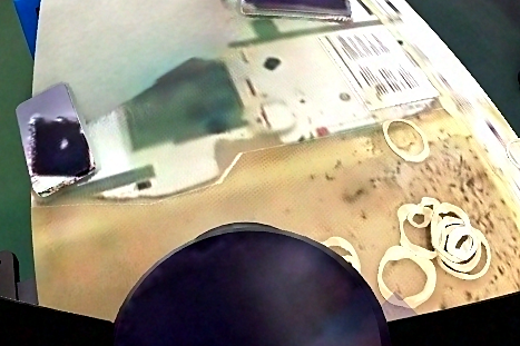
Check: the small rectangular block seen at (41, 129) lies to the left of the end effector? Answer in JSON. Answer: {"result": true}
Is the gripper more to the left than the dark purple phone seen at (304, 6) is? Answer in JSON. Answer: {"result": true}
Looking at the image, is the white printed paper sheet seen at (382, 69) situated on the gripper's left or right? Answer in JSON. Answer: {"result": "right"}
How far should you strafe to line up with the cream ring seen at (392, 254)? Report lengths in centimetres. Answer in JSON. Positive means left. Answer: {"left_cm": -10.3}
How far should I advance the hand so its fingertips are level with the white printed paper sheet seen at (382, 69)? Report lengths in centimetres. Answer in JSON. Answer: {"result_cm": 33.7}
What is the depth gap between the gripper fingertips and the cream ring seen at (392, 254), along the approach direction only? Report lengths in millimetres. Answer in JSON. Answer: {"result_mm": 181}
